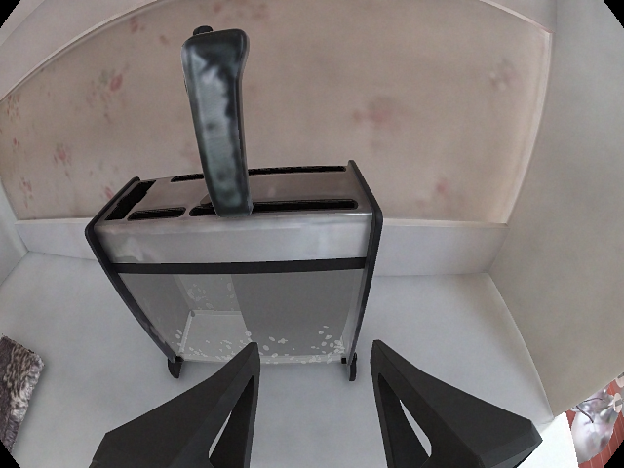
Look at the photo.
Operator: Distance from the end of the fingers to the point at (157, 211), please.
1) 8.9 centimeters 2) 13.4 centimeters
Robot: 2)
Operator: What distance is the cleaver at (224, 63) from the robot's fingertips?
1) 25.2 centimeters 2) 13.4 centimeters
Robot: 2)
Operator: Is my end effector aligned on the point at (291, 175) inside 5 centimeters?
1) Yes 2) No
Robot: 2)
Operator: As the gripper's camera sees it, which way, up or down, to aim at the point at (294, 174)?
1) down 2) up
Robot: 2)
